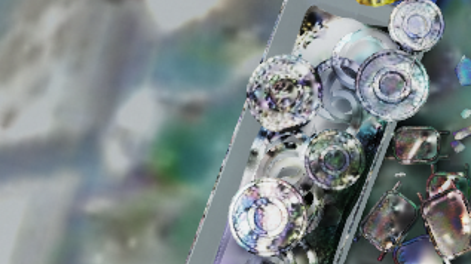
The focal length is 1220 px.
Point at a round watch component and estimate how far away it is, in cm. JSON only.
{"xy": [278, 83], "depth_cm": 79.1}
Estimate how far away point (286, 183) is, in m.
0.777
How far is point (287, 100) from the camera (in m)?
0.790
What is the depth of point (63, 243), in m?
0.845
